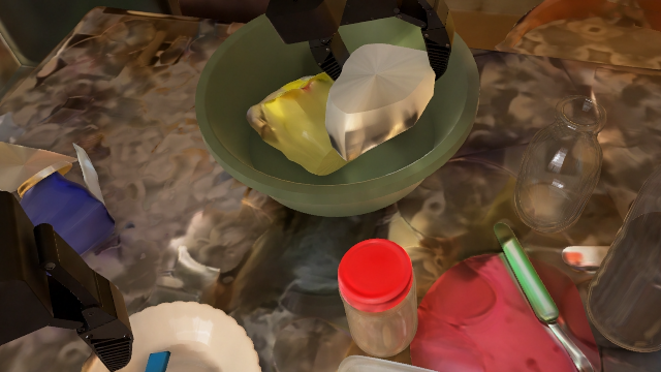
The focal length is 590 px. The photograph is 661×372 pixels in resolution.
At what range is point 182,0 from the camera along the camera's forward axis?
0.90 metres

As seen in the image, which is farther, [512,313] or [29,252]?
[512,313]

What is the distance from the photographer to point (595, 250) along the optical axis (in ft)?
1.81

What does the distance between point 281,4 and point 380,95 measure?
0.15 meters

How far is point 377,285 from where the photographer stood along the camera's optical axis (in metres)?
0.44

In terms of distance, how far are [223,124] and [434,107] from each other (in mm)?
237

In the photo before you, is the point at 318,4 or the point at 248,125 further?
the point at 248,125

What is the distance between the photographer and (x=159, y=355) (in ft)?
1.67

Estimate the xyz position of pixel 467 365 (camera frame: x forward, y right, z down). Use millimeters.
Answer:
(508, 118, 154)

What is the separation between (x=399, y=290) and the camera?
1.432 feet

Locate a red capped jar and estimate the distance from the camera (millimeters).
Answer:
[385,337], 482 millimeters

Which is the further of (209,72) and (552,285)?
(209,72)

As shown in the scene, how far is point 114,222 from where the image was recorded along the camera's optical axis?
24.40 inches

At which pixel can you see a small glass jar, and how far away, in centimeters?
(556,162), 51.1 centimeters

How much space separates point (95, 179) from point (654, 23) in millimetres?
1038

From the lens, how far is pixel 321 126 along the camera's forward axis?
0.60m

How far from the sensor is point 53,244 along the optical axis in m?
0.28

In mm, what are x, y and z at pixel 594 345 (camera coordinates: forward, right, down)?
(509, 227, 137)

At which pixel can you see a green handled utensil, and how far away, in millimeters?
[533,290], 533 millimeters

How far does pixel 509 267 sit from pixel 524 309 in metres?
0.04
